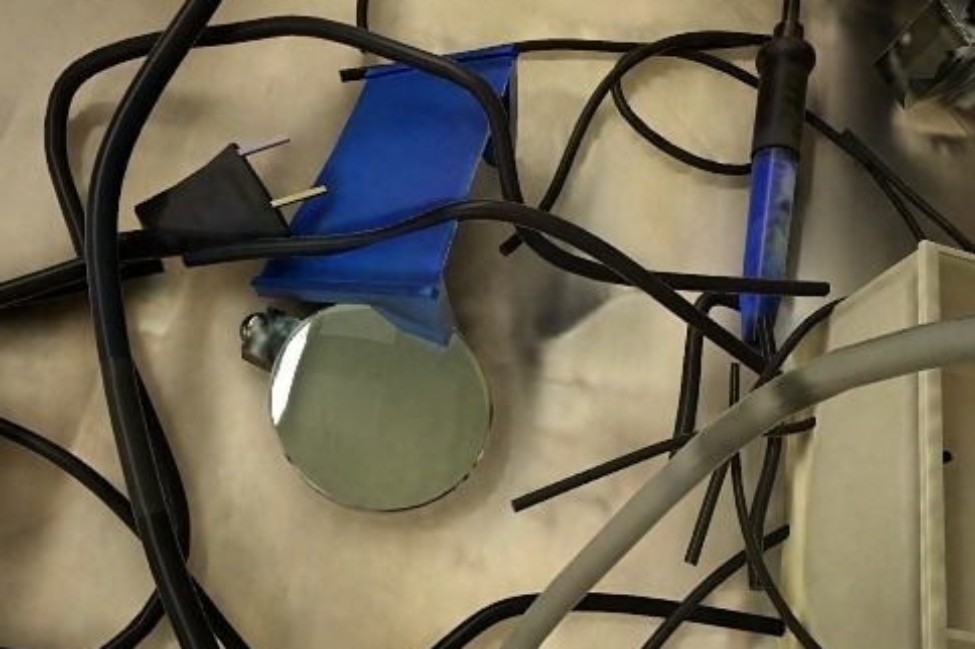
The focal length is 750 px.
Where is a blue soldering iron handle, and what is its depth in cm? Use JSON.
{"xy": [766, 230], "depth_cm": 26.0}
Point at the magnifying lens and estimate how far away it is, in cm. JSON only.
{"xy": [367, 414], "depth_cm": 21.0}
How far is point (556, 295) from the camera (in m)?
0.25
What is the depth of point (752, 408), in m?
0.12
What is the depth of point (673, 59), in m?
0.29
